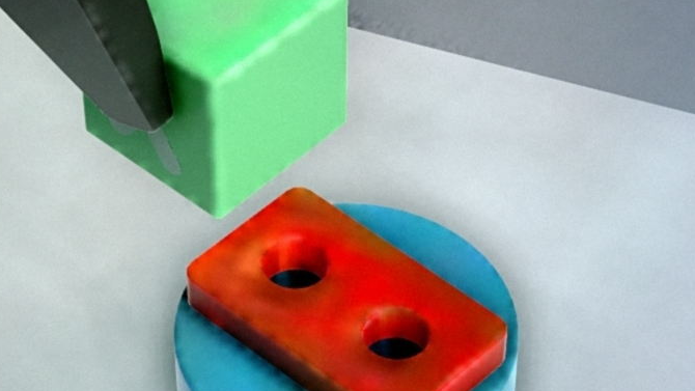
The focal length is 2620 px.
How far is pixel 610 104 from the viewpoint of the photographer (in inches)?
17.56

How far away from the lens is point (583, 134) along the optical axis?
0.441m

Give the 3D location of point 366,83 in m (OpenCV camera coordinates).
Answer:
(0.003, -0.019, 0.449)

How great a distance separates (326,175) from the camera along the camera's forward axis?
1.422ft

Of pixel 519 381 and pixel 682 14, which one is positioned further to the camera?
pixel 682 14

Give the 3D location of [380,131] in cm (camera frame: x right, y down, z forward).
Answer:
(0.6, -1.1, 44.1)

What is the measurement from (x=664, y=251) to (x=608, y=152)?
2.4 cm

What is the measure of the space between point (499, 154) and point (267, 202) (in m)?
0.040

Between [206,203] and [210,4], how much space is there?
0.028 meters

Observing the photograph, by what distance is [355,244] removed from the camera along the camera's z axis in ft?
1.293

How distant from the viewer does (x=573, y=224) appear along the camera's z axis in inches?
16.78

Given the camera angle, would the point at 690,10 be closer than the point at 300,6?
No

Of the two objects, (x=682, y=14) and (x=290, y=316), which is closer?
(x=290, y=316)

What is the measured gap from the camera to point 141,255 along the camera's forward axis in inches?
16.57

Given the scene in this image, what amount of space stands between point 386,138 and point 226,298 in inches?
2.52

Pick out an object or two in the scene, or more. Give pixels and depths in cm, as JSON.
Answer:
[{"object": "green cube", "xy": [268, 100], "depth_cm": 35.7}, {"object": "red block", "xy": [371, 388], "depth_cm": 37.4}]

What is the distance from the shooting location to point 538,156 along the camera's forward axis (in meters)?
0.437

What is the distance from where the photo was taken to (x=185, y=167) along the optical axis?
0.361m
